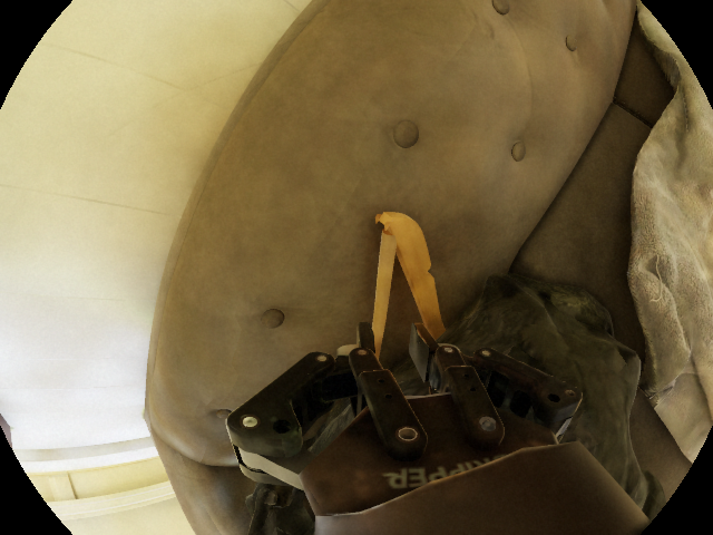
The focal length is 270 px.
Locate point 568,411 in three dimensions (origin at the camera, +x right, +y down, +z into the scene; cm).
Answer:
(8.2, 5.6, 7.0)

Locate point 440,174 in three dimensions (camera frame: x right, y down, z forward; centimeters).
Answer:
(6.1, -6.7, 18.0)

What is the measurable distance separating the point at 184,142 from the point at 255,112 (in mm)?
108

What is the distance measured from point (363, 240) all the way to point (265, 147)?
3.57 inches

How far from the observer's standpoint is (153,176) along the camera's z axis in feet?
0.660

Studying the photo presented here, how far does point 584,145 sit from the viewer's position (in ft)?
0.734

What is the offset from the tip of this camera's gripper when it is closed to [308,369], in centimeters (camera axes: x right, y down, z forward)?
(-4.0, -0.3, -6.4)

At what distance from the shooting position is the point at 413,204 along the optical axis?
18.3 cm

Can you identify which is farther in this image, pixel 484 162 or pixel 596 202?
pixel 596 202

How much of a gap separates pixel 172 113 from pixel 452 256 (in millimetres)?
302

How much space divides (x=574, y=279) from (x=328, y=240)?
27.3 centimetres

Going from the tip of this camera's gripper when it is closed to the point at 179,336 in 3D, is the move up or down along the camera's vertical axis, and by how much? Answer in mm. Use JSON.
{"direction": "down", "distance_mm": 20}

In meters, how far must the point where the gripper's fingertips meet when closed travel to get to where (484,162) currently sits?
0.153

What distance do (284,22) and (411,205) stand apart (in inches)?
8.92

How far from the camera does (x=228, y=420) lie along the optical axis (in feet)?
0.220

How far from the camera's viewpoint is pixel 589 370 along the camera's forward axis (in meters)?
0.117

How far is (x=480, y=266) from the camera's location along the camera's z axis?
0.878 ft

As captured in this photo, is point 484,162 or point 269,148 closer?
point 269,148

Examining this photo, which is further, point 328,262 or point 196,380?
point 196,380

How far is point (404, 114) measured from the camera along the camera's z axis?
15.1cm

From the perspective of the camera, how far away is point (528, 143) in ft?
0.663

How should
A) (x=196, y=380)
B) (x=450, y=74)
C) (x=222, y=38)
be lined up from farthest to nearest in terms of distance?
(x=196, y=380)
(x=222, y=38)
(x=450, y=74)

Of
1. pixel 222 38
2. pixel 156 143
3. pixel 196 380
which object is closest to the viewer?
pixel 222 38

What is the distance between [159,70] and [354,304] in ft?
0.891

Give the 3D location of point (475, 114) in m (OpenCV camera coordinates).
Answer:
(0.085, -0.110, 0.159)

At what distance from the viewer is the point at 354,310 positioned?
221mm

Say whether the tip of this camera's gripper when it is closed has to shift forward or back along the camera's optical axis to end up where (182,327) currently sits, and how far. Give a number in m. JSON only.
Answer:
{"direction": "forward", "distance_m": 0.040}
